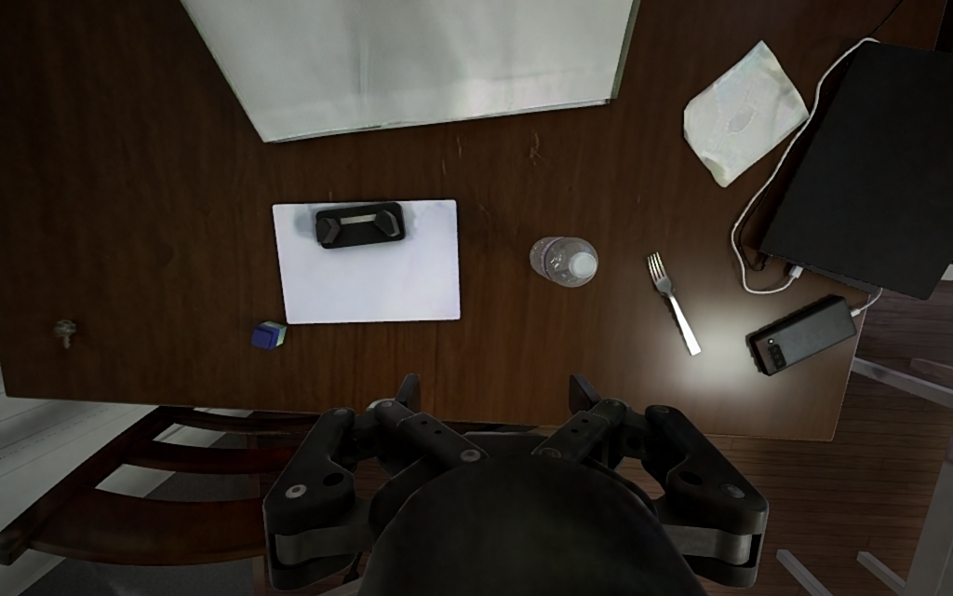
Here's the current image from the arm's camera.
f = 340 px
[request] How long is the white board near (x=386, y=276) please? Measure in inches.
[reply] approx. 11.8 inches
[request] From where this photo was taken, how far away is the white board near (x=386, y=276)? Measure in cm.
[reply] approx. 57.0 centimeters
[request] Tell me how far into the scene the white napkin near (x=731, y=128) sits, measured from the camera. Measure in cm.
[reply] approx. 53.8 centimeters
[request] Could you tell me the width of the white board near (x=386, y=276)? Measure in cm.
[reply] approx. 19.9 centimeters
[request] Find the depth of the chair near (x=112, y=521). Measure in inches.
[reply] approx. 19.4 inches
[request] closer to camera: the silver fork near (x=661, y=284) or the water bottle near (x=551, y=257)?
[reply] the water bottle
